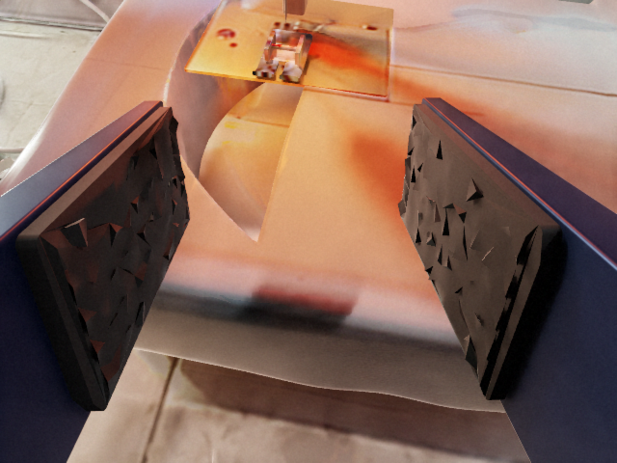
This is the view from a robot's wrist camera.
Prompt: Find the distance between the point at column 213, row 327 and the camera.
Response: It's 112 mm away.

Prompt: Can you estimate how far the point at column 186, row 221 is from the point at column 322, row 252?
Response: Looks like 36 mm.

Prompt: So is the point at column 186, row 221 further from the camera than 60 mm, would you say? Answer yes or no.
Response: Yes

